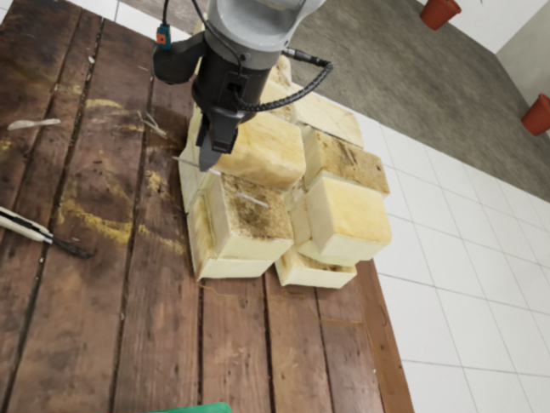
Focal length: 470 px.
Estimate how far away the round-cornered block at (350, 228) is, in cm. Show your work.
Real size: about 11.9 cm
Edge pixels: (342, 181), (356, 259)
Size in the image = sqrt((356 - 342)^2 + (259 - 181)^2) = 79 px
Distance from the camera = focal length * real size / size in the image = 470 * 11.9 / 79 = 70.8 cm
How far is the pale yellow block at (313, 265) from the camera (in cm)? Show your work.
Real size: about 13.2 cm
Edge pixels: (275, 264), (356, 268)
Size in the image = sqrt((356 - 275)^2 + (268 - 264)^2) = 81 px
Distance from the camera = focal length * real size / size in the image = 470 * 13.2 / 81 = 76.6 cm
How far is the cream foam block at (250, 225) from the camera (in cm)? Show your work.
Real size: about 11.3 cm
Edge pixels: (242, 178), (256, 258)
Size in the image = sqrt((256 - 242)^2 + (258 - 178)^2) = 81 px
Distance from the camera = focal length * real size / size in the image = 470 * 11.3 / 81 = 65.6 cm
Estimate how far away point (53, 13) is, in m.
0.785
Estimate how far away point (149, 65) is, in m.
0.850
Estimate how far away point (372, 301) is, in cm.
129.9
